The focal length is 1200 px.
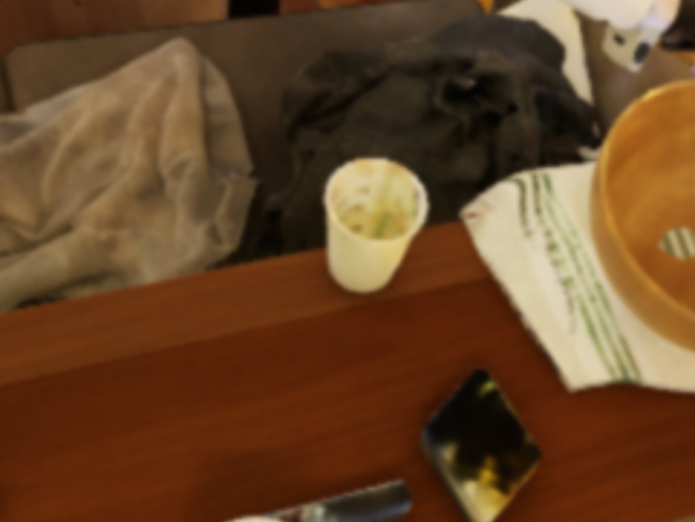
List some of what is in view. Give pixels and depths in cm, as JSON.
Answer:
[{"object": "patterned paper cup", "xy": [364, 206], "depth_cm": 110.9}]

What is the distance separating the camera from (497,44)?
1.799 meters

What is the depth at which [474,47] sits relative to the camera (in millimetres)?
1801

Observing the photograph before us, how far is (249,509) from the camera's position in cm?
101.0

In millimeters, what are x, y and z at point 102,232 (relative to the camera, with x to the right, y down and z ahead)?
(-334, -40, 1768)

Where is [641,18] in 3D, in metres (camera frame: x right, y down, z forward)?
(0.373, -0.311, 1.498)

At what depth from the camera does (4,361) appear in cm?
105.4

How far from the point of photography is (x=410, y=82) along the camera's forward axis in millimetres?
1709

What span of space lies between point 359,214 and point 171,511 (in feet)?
1.013

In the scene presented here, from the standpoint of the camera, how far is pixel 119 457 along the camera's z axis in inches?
40.26

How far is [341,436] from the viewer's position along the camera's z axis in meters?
1.049

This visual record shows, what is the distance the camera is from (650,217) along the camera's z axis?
1.166 m

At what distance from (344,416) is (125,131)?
2.994ft
